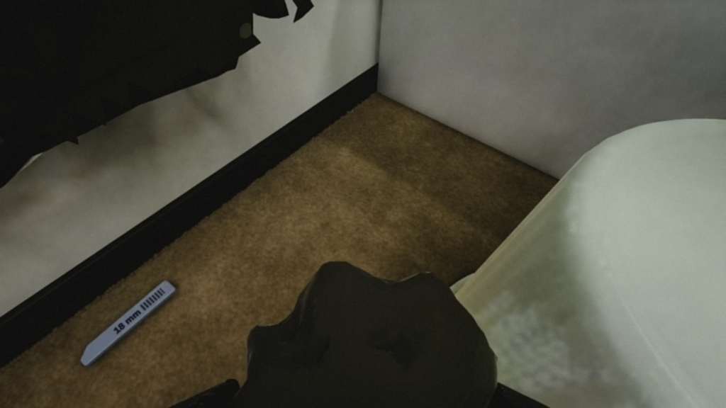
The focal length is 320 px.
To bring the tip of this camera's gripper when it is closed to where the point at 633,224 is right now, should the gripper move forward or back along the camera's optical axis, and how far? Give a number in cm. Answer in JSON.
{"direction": "forward", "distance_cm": 5.2}

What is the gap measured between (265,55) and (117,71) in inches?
8.69

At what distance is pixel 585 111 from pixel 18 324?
0.68 metres

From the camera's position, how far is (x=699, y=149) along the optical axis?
0.17 m

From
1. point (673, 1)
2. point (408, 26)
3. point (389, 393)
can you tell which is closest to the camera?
point (389, 393)

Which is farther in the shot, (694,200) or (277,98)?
(277,98)

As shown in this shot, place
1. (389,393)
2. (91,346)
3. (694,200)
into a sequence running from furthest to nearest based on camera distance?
(91,346) → (694,200) → (389,393)

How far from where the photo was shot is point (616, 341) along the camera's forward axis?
0.11 metres

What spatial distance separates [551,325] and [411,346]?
3.78 inches

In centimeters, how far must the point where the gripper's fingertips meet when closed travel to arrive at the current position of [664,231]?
14.2

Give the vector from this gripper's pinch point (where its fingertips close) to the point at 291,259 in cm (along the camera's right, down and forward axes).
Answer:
(-9.0, 2.3, 32.8)

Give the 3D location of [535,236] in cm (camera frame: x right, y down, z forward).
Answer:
(8.8, 1.6, 16.4)

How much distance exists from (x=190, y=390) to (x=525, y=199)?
481 mm

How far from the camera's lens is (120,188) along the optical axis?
34.2 centimetres

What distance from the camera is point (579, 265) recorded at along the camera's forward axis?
0.13 metres

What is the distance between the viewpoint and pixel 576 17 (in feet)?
1.18

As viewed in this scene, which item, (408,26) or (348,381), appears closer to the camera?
(348,381)

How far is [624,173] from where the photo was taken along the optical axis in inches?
6.07

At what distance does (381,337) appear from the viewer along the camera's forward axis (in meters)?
0.08

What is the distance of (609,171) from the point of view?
0.15m

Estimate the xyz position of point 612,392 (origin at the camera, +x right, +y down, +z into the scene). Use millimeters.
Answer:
(85, 64, 110)

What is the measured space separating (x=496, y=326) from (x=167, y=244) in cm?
40.7

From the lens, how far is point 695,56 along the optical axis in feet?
1.05

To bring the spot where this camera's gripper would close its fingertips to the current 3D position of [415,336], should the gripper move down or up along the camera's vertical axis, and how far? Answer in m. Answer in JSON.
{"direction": "up", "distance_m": 0.017}

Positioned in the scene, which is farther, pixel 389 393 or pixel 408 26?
pixel 408 26

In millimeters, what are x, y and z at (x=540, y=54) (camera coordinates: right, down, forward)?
(223, -188, 404)

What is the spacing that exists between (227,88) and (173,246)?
21.6cm
